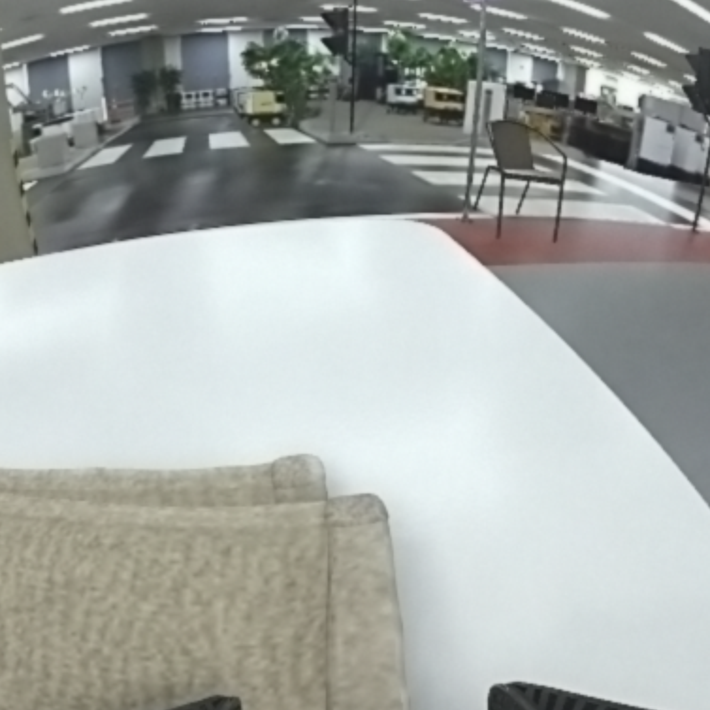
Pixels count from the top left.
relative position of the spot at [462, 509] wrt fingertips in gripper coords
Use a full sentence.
Expressed in the hand's own frame, the displacement to the spot at [462, 509] is 0.040 metres to the right, 0.012 metres up and 0.079 metres forward.
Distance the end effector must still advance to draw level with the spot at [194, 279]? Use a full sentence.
Along where the gripper points, the separation between its tips and the spot at [194, 279] is 0.231 metres.
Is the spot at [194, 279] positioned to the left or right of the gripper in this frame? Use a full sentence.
Horizontally, the spot at [194, 279] is offset from the gripper to the left.
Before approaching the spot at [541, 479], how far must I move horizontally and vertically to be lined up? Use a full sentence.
The gripper is lined up with the spot at [541, 479] once it moves 0.075 metres to the right and 0.018 metres up.
